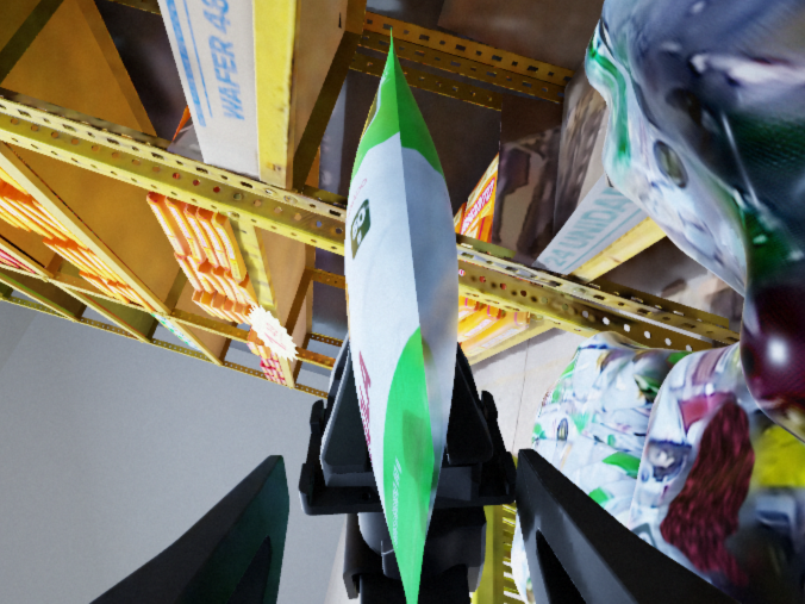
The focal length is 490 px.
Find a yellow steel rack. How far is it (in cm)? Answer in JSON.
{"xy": [180, 162], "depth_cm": 53.9}
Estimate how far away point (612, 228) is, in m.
0.415
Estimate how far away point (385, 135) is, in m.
0.169
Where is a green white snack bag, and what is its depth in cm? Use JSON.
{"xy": [397, 348], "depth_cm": 10.0}
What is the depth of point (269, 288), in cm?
84.0
